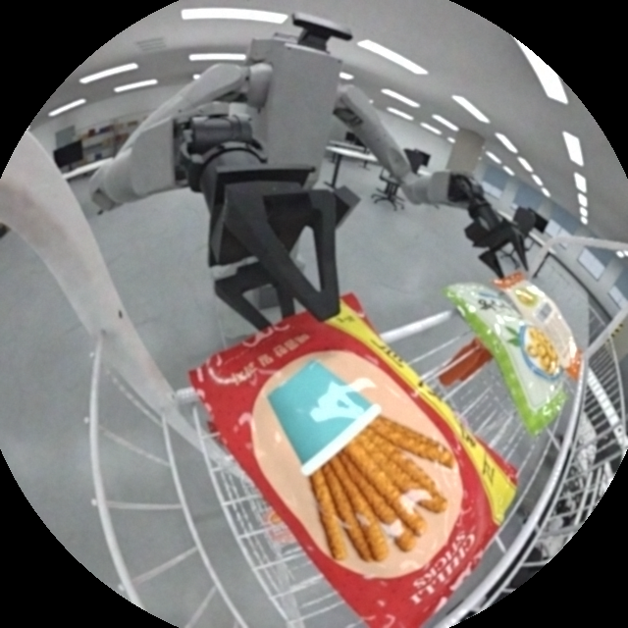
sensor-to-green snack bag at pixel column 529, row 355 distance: 17.4 cm
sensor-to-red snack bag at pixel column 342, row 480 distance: 8.3 cm
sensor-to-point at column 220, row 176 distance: 11.0 cm
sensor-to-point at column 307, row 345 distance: 14.6 cm
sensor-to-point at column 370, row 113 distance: 58.3 cm
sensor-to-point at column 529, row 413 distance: 14.2 cm
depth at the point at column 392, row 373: 12.7 cm
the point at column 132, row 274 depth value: 143.5 cm
